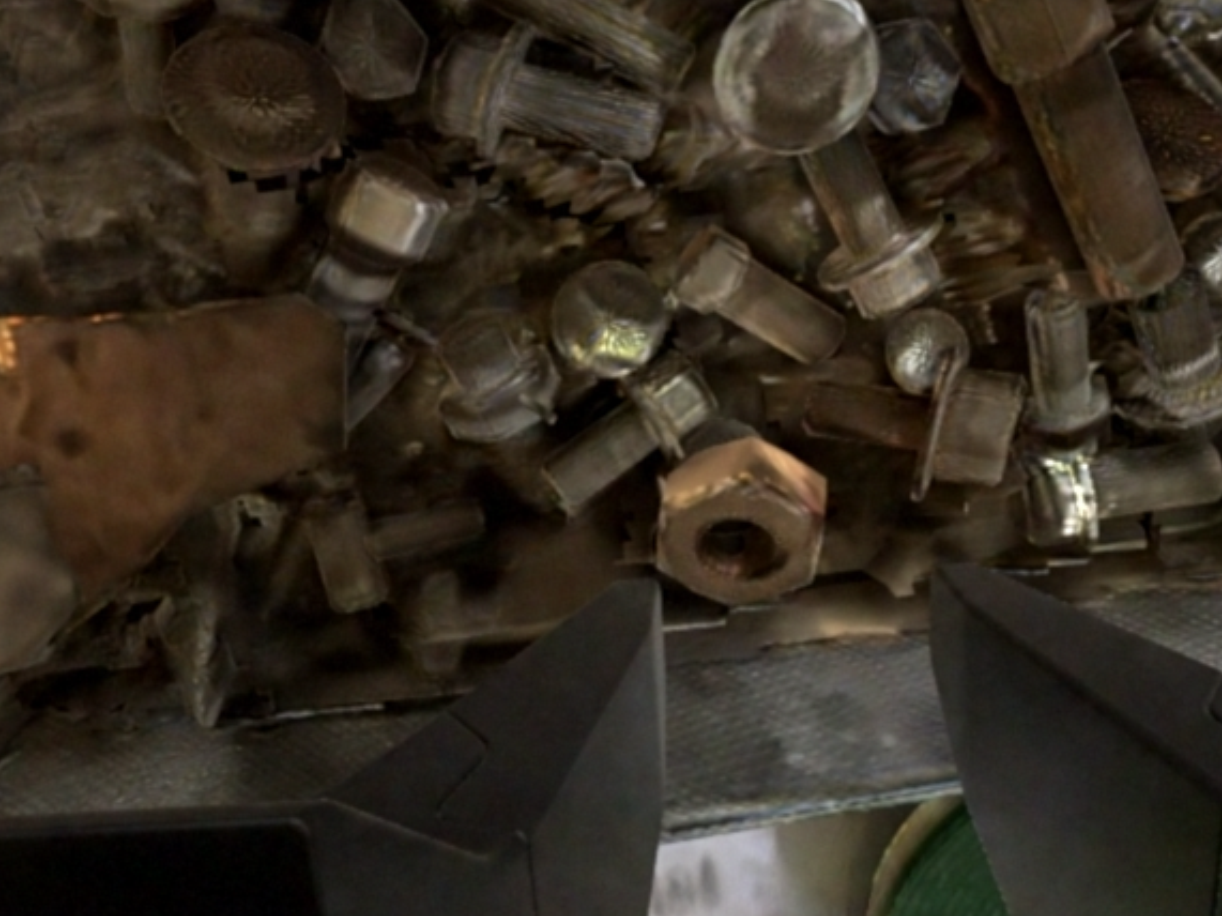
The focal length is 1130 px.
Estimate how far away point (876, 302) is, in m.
0.13
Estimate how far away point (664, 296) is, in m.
0.13
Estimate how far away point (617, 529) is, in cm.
14.5
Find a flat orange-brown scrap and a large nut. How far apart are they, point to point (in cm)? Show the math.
Flat orange-brown scrap: pixel (163, 390), depth ≈ 13.2 cm
Large nut: pixel (700, 484), depth ≈ 13.2 cm
Difference across the image ≈ 6.4 cm
Depth difference = 13.2 - 13.2 = 0.0 cm
Total distance = sqrt(difference across the image^2 + depth difference^2) = sqrt(6.4^2 + 0.0^2) = 6.4 cm
